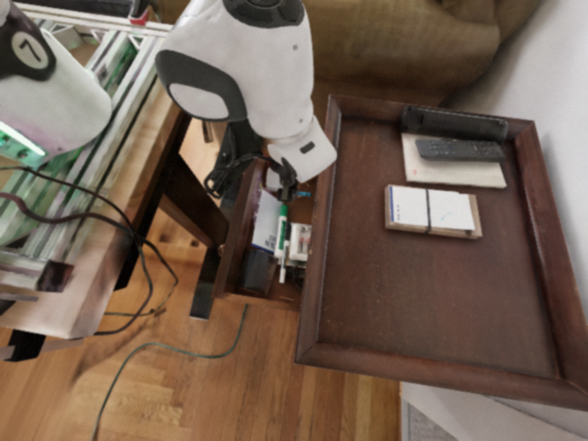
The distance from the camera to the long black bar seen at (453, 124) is 0.476m.
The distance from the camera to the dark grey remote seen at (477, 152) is 0.462m.
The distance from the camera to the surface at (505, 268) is 0.414m.
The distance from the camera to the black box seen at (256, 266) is 0.472m.
